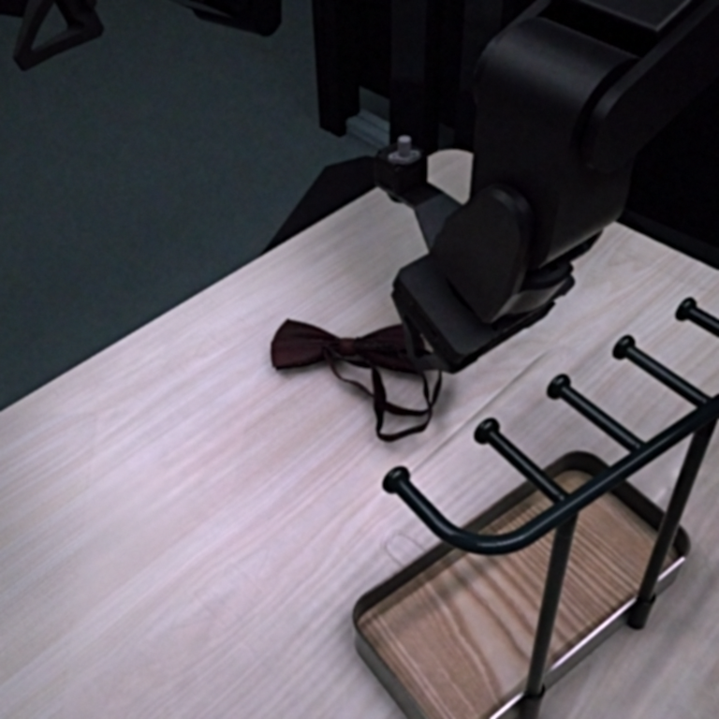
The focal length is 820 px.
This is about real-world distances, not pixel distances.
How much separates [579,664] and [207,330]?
38.3 cm

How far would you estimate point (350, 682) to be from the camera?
0.470 meters

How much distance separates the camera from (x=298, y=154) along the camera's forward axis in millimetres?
2085

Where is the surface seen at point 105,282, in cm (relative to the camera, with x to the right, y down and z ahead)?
(-54.5, -16.6, 174.8)

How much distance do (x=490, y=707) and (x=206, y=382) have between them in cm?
31.9

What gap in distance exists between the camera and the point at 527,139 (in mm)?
377

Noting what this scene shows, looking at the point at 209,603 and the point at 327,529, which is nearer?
the point at 209,603

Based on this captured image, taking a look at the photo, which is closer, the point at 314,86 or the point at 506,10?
the point at 506,10

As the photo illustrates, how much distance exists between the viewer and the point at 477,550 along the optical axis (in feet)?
1.018

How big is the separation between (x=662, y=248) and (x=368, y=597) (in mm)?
445

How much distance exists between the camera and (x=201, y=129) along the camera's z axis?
2179 millimetres

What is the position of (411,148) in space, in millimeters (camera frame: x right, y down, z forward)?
(33, -133, 513)

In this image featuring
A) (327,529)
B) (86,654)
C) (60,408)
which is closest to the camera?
(86,654)

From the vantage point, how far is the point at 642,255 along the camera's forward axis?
2.407ft

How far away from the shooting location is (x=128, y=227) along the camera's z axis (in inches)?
74.16

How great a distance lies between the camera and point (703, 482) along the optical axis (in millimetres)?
561

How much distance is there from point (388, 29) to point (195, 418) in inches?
59.73
